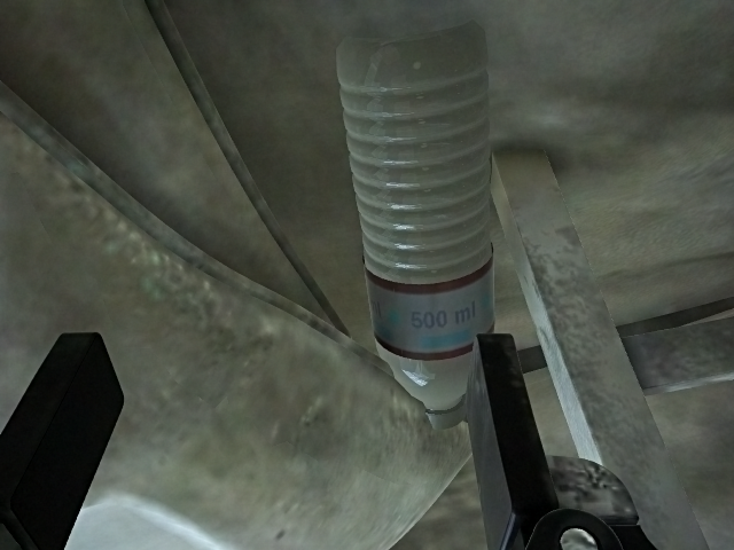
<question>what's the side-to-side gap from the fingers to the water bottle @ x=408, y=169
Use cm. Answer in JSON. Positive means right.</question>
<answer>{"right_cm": 3.2}</answer>
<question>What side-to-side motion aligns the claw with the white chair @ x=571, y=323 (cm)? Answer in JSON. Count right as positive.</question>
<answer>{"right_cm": 10.5}</answer>
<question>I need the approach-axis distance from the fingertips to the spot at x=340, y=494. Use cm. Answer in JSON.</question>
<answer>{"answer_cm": 5.3}</answer>
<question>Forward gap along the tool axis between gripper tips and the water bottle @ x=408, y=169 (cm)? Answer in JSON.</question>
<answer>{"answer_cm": 11.9}</answer>
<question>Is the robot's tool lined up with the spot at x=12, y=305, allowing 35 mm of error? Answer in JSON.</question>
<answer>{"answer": false}</answer>
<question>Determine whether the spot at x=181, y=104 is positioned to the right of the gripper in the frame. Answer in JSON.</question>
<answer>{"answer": false}</answer>
